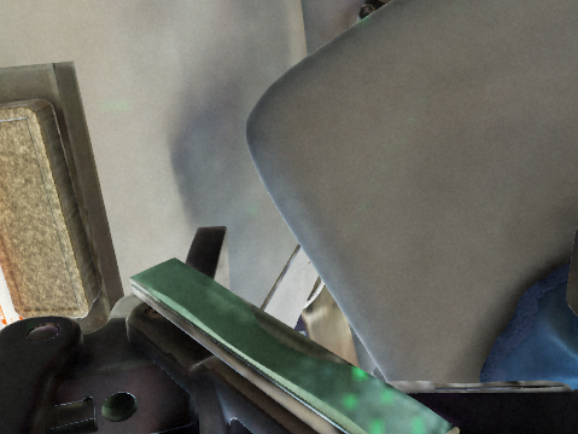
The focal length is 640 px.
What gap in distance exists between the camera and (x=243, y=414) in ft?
0.28

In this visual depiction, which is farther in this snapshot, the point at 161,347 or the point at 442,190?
the point at 442,190

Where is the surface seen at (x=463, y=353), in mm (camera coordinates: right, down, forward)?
(139, 108, 512)

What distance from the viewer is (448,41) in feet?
1.45

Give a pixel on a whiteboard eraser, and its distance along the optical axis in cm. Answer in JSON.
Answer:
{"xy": [35, 273], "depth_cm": 37.8}

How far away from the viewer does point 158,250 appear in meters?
0.61

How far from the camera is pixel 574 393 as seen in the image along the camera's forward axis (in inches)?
3.79

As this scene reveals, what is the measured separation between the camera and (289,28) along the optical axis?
43.00 inches

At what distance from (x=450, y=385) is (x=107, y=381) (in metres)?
0.06

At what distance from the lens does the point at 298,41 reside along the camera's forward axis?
1153 millimetres

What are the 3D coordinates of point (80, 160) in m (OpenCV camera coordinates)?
(-0.118, -0.032, 0.362)

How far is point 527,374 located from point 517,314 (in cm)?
4.3

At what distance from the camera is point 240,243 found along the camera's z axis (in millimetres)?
829

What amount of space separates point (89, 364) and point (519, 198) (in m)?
0.41

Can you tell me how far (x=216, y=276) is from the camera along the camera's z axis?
131 mm

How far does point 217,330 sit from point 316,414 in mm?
21
